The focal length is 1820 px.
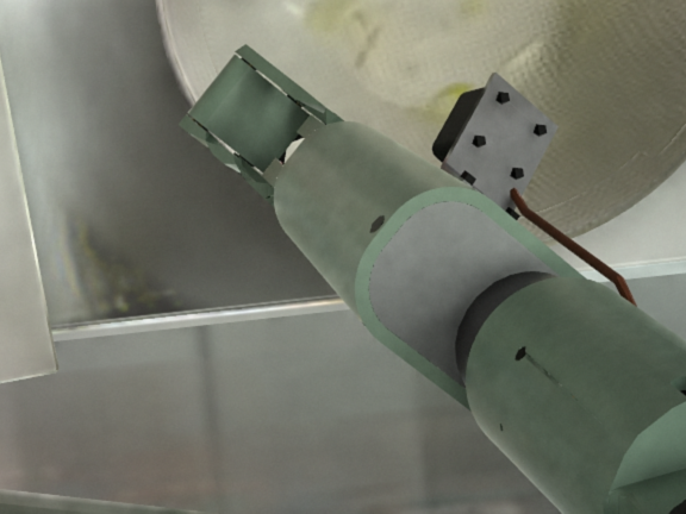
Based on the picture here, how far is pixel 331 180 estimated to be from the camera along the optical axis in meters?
0.485

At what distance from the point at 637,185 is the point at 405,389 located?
2.746 feet

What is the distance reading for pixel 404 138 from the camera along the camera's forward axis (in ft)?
2.506

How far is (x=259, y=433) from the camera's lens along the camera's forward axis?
154.1cm

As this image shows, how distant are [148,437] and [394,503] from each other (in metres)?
0.216

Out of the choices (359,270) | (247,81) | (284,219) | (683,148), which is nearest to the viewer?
(359,270)

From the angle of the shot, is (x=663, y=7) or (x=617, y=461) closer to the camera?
(x=617, y=461)

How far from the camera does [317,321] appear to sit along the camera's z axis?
5.096ft

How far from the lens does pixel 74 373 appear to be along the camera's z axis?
1.553 meters

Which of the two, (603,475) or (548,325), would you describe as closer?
(603,475)

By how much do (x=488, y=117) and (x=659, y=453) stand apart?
195 millimetres

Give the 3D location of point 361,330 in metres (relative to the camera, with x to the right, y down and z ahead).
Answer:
(0.016, 0.062, 1.551)

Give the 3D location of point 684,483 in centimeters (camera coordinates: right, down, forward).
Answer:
(6.6, 4.4, 35.4)

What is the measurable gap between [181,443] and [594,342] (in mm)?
1173

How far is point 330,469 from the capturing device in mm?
1535

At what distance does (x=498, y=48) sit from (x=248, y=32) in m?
0.107

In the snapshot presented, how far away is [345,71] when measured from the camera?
2.538 feet

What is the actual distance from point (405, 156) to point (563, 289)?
0.237ft

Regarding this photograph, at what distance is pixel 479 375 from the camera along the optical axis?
0.424 metres

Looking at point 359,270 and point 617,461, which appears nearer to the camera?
point 617,461

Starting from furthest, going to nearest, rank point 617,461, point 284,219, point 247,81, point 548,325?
point 247,81, point 284,219, point 548,325, point 617,461

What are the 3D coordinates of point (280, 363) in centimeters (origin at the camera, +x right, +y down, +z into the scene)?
(-5.3, 9.1, 154.9)

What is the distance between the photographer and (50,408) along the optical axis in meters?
1.549
